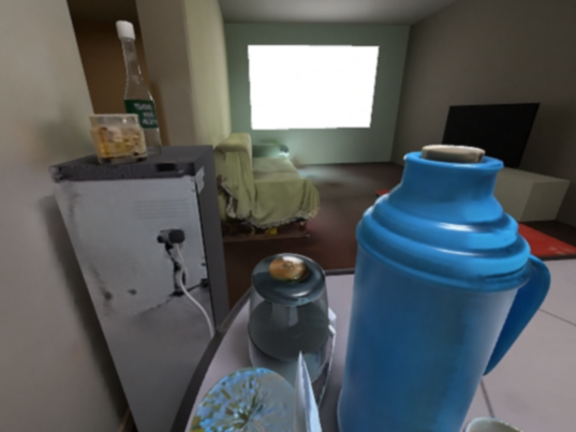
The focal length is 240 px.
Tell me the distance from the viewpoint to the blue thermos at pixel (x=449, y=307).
Its depth is about 180 mm.
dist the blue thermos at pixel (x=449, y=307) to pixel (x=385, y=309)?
Straight line: 46 mm.
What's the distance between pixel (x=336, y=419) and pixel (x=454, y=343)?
The distance is about 243 mm.
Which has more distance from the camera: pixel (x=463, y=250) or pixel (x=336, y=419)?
Pixel (x=336, y=419), it's more distant.
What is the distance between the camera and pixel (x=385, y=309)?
Around 209 mm.
